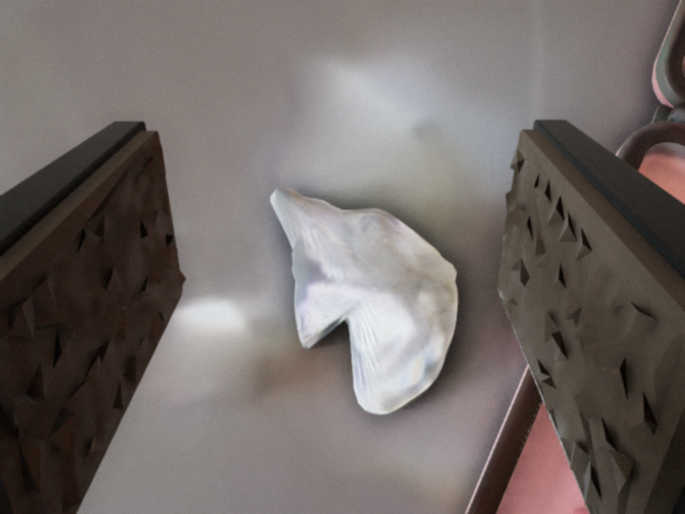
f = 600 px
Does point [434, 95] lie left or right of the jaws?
right
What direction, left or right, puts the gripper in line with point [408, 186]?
right
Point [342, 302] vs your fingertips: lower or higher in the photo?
lower
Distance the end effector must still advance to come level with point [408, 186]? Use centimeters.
4.7
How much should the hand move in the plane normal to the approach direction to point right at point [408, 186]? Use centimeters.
1.4 right, 1.4 down
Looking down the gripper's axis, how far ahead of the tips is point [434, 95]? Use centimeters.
6.0
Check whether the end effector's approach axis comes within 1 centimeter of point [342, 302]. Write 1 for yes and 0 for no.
0
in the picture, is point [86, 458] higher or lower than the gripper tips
lower
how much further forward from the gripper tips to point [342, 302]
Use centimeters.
2.0
